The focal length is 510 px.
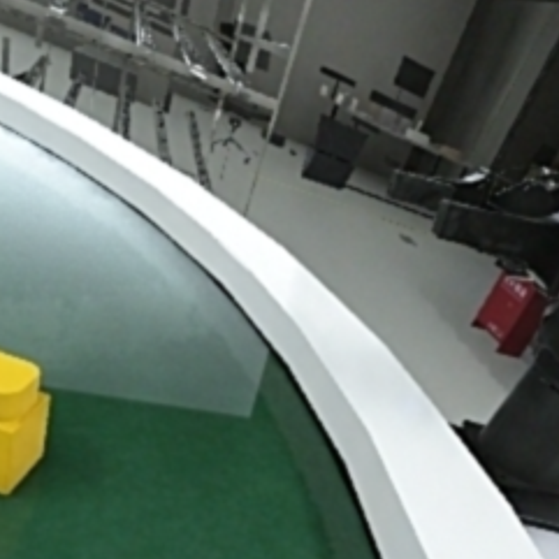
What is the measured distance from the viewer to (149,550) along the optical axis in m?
0.225

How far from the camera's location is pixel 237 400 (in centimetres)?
36.1

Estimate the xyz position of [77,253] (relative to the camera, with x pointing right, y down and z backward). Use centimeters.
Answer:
(-17.5, -1.3, -49.2)

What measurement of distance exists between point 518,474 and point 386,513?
0.185 metres

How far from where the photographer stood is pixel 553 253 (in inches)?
10.83

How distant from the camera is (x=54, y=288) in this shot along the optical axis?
422mm

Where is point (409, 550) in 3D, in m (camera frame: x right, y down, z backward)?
(0.067, 0.140, -0.232)

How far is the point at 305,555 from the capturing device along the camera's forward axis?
247mm

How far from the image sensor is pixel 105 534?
8.96 inches

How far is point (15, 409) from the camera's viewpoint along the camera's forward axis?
224 millimetres

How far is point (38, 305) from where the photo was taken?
394 millimetres

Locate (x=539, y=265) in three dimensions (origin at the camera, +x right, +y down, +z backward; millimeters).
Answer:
(147, -5, -280)

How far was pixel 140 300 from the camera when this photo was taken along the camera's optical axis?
45.1 cm
